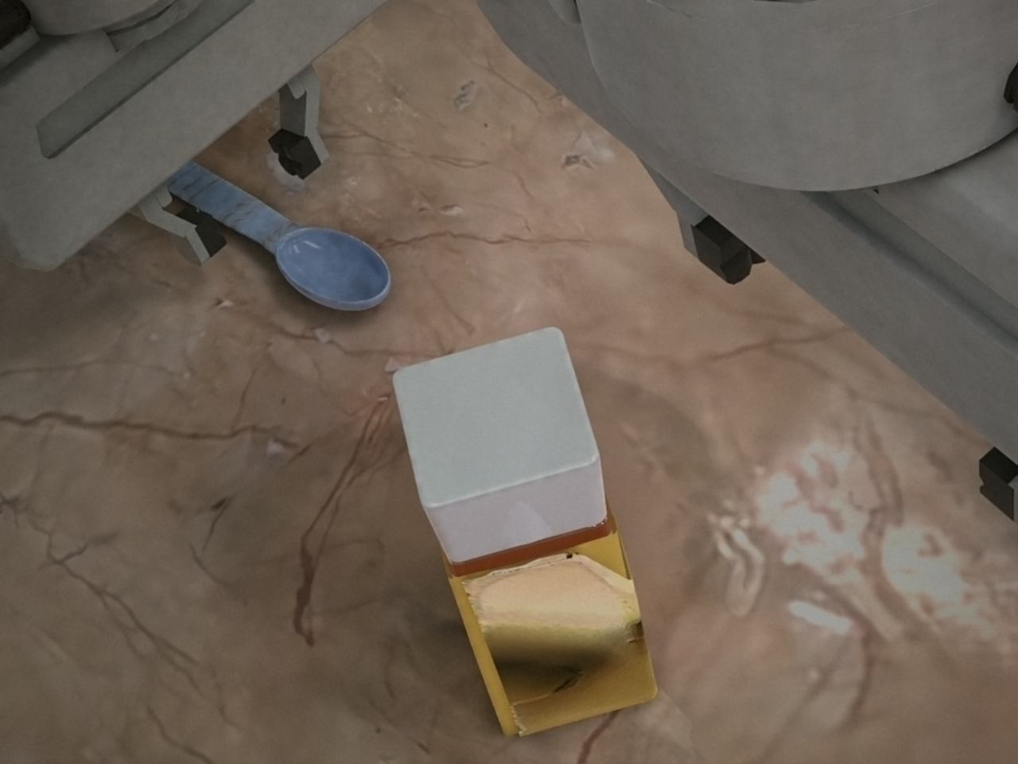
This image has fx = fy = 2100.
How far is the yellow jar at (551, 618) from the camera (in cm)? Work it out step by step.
True size ≈ 5.6 cm
Edges: (470, 644), (635, 592)
Size in the image = √((635 − 470)² + (644 − 592)²) = 173 px
Depth = focal length × true size / size in the image = 2100 × 5.6 / 173 = 68.0 cm
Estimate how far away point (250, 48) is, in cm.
83.1
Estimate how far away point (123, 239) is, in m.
0.91
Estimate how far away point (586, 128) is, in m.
0.90
